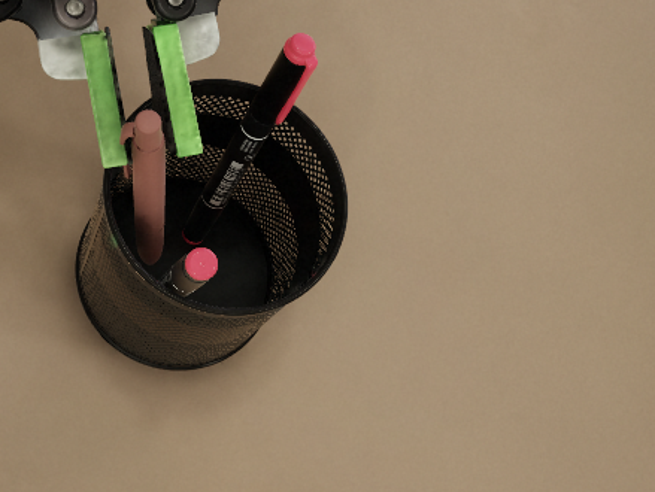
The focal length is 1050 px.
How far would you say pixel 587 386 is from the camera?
1.570ft

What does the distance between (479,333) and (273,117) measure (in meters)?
0.166

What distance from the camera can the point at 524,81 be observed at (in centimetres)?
51.8

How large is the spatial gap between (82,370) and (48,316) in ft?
0.083

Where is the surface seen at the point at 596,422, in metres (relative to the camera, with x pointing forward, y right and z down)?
(0.475, 0.119, 0.079)

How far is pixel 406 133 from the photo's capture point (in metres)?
0.488

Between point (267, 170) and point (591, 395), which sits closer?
point (267, 170)

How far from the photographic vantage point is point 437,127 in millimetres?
494

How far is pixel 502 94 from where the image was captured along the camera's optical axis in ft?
1.677

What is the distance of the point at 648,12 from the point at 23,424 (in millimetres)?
375

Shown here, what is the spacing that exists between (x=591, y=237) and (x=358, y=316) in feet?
0.414

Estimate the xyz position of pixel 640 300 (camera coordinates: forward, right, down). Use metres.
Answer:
(0.501, 0.147, 0.026)

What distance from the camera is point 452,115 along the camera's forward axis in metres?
0.499

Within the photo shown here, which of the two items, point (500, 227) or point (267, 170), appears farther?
point (500, 227)

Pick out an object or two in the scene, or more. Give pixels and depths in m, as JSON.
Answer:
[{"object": "dusty pink pen", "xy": [149, 243], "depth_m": 0.370}, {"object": "black pen", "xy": [243, 155], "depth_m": 0.374}]

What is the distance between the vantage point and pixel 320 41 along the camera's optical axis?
0.488 metres

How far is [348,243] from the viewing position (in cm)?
46.2

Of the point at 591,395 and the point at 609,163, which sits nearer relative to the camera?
the point at 591,395
